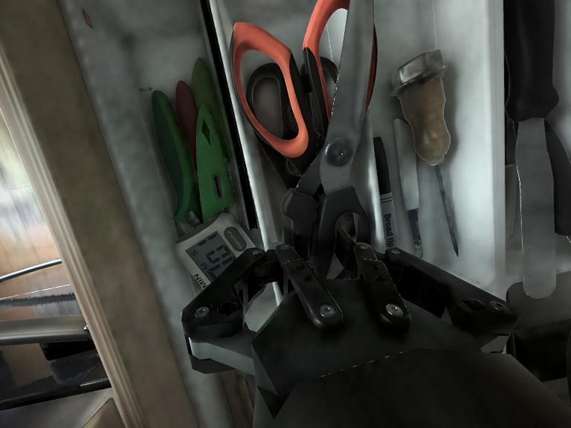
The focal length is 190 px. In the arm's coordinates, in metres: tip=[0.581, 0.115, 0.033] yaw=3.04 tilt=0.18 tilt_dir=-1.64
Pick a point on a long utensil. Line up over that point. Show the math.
Long utensil: at (536, 31)
Spot straight below the gripper: (308, 232)
Gap right in the picture ≈ 0.165 m
Gap up in the picture ≈ 0.164 m
Picture right, in the arm's axes = (cos(yaw), sin(yaw)) = (cos(3.04), sin(3.04)) = (-0.995, 0.101)
Picture up, in the arm's axes = (-sin(yaw), cos(yaw)) = (-0.101, -0.995)
Move = gap right * picture right + gap up * picture up = 0.165 * (-0.995, 0.101) + 0.164 * (-0.101, -0.995) = (-0.181, -0.147) m
Target = tip + move = (0.581, 0.115) + (-0.181, -0.147) = (0.400, -0.032) m
Distance to move = sqrt((-0.181)^2 + (-0.147)^2) = 0.233 m
Lined up before moving (within 0.02 m)? 0.233 >= 0.02, so no
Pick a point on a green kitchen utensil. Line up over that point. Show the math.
Green kitchen utensil: at (209, 166)
Spot straight below the gripper: (308, 232)
Gap right in the picture ≈ -0.093 m
Gap up in the picture ≈ 0.062 m
Picture right, in the arm's axes = (cos(yaw), sin(yaw)) = (cos(3.04), sin(3.04)) = (-0.995, 0.101)
Picture up, in the arm's axes = (-sin(yaw), cos(yaw)) = (-0.101, -0.995)
Move = gap right * picture right + gap up * picture up = -0.093 * (-0.995, 0.101) + 0.062 * (-0.101, -0.995) = (0.086, -0.071) m
Target = tip + move = (0.581, 0.115) + (0.086, -0.071) = (0.667, 0.044) m
Distance to move = sqrt(0.086^2 + (-0.071)^2) = 0.112 m
Lined up before moving (within 0.02 m)? 0.112 >= 0.02, so no
